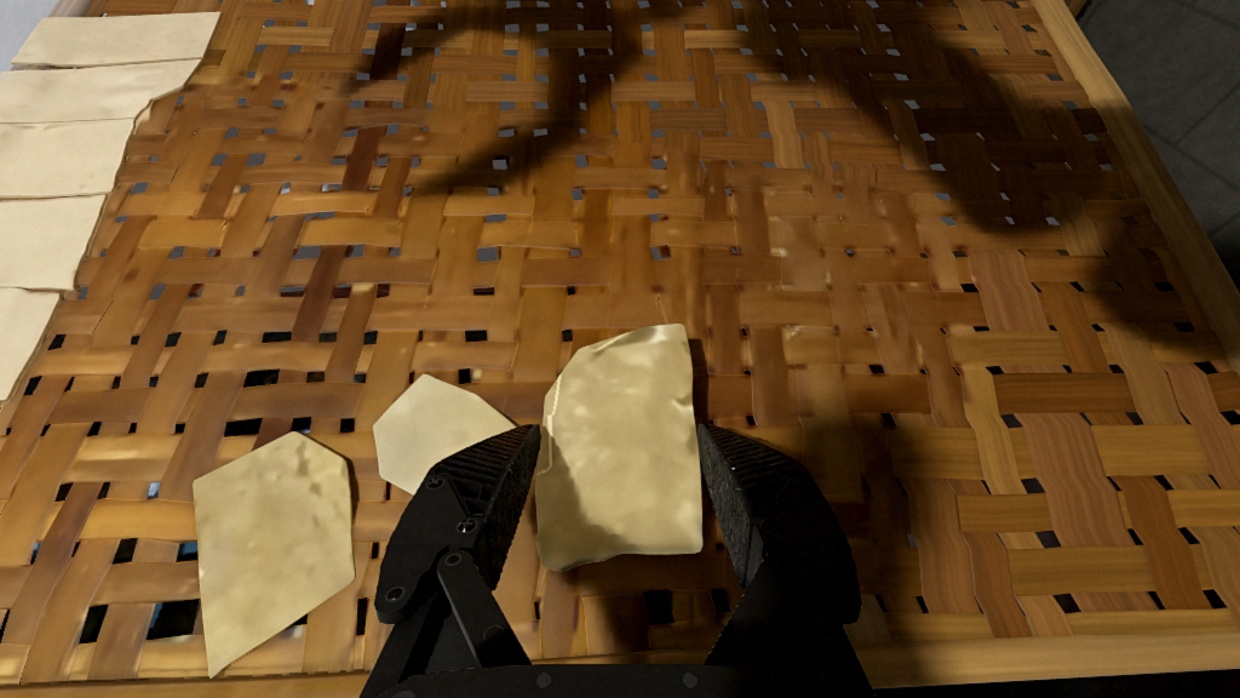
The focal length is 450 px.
proximity winner the flat dough sheet near <615, 411> vs the woven bamboo tray = flat dough sheet
the flat dough sheet near <615, 411> aperture needed (meters) = 0.068
true distance the flat dough sheet near <615, 411> to the woven bamboo tray near <788, 301> (meters) = 0.125
